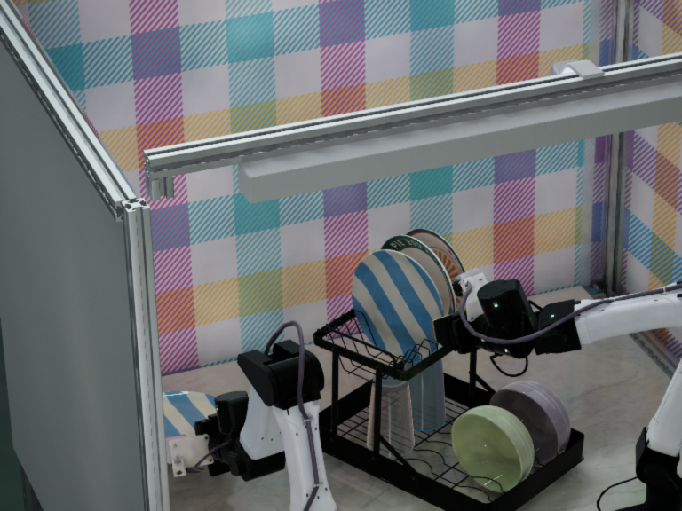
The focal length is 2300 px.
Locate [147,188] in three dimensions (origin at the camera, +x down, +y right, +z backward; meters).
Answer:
(-0.086, -0.248, -2.959)

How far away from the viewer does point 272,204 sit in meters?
4.265

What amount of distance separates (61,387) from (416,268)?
2.082 ft

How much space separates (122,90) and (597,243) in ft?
3.543

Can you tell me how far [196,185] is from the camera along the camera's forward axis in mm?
4187

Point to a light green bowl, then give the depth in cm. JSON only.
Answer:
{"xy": [482, 443], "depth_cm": 399.5}

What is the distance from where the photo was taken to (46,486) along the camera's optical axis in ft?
13.285

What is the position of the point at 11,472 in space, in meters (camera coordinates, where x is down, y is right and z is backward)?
(0.507, -0.770, -5.377)

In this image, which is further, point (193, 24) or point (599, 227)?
point (599, 227)

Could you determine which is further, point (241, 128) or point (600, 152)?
point (600, 152)

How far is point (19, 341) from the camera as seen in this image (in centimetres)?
403.1

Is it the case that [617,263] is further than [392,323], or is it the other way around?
[617,263]

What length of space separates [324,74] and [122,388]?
1.082m

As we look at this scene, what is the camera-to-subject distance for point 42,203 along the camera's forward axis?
3.586 m

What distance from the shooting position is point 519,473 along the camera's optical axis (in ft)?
12.954

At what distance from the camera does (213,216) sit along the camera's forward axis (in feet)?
13.879

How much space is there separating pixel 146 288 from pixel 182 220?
121.8 centimetres

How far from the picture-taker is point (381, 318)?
399.6 cm

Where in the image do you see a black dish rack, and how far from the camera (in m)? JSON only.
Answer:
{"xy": [367, 460], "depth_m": 3.979}
